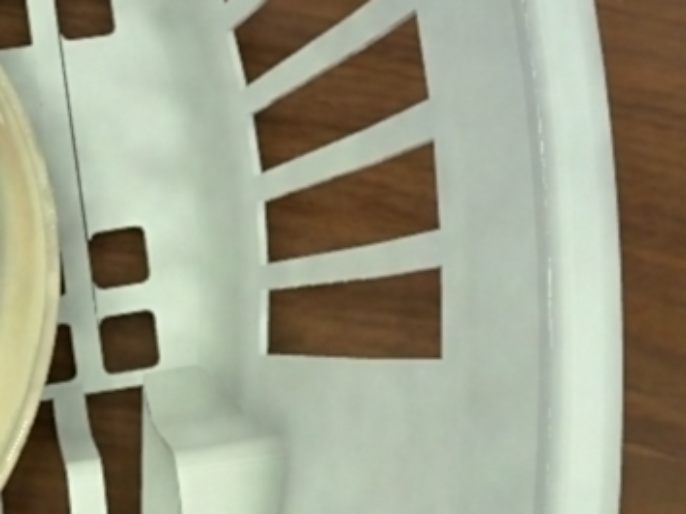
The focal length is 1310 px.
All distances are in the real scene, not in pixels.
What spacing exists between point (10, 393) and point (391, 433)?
8.5 cm

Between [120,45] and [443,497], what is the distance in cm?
16.6

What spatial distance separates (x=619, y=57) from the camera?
380 mm

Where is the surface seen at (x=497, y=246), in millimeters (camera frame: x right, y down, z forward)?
(23, -2, 209)

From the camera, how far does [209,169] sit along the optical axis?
0.34 meters

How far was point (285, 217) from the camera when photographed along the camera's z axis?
35.2 cm

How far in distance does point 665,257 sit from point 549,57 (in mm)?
196

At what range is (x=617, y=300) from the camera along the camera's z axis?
19.7 cm

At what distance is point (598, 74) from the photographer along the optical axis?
0.20 m

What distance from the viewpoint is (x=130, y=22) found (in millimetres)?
335

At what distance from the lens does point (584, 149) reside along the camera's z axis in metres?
0.20

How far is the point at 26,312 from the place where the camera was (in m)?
0.28

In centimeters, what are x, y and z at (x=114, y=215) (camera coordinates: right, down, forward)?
(-5.9, -1.1, 33.1)

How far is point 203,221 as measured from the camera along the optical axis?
0.34m

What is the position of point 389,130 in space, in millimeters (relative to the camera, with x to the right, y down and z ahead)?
(8, -23, 243)

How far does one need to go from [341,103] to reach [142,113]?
0.06 m
